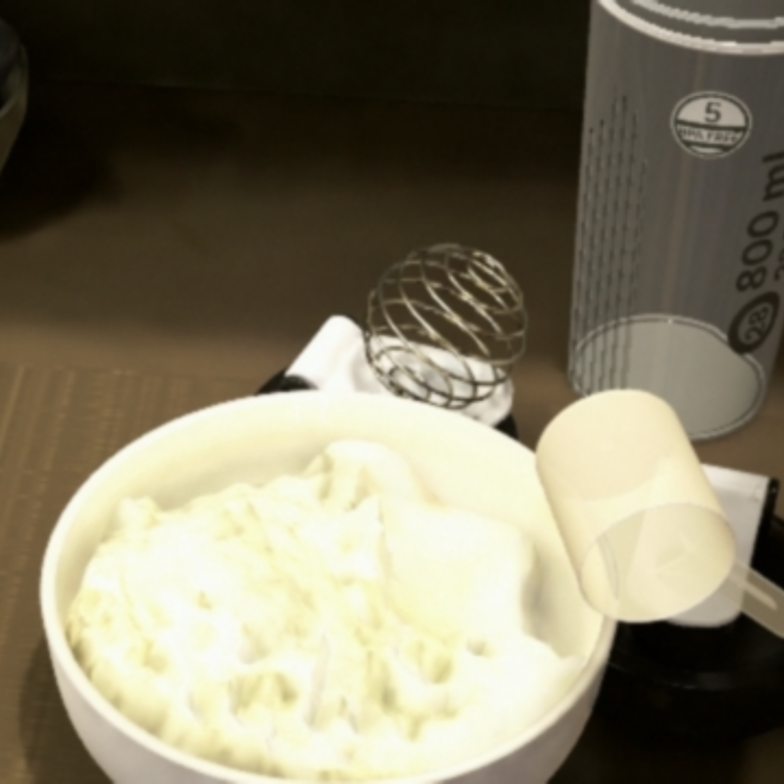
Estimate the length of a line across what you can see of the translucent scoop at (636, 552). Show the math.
Actual size ≈ 4.7 cm
Opposite edges: (580, 592), (716, 498)
Size in the image = √((716 - 580)² + (592 - 498)²) = 165 px
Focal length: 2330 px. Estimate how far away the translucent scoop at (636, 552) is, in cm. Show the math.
Distance = focal length × actual size / size in the image = 2330 × 4.7 / 165 = 66.4 cm
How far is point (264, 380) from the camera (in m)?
0.847
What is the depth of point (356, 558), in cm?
68.1
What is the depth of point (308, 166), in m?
0.952
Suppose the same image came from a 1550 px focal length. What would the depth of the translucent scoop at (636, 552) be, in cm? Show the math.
Distance = focal length × actual size / size in the image = 1550 × 4.7 / 165 = 44.2 cm
